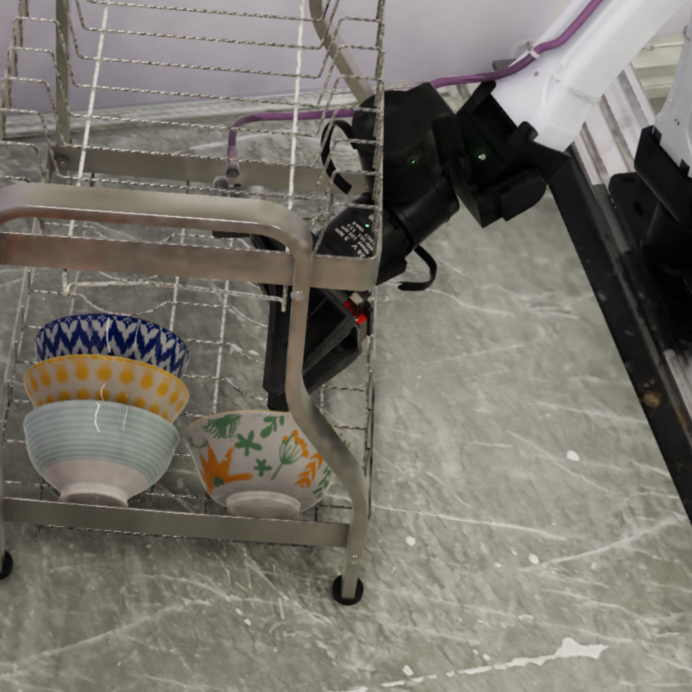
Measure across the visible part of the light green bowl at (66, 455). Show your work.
Actual size ~ 10.5 cm
Edges: (26, 446), (171, 458)
Size in pixels = sqrt((171 - 26)**2 + (458 - 446)**2) = 145 px
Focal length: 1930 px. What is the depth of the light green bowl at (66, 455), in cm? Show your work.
Distance from the camera = focal length * actual size / size in pixels = 1930 * 10.5 / 145 = 139.8 cm
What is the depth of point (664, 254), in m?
1.65
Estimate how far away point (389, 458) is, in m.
1.53
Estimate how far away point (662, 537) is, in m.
1.50
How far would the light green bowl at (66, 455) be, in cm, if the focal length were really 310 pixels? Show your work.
Distance from the camera = focal length * actual size / size in pixels = 310 * 10.5 / 145 = 22.4 cm
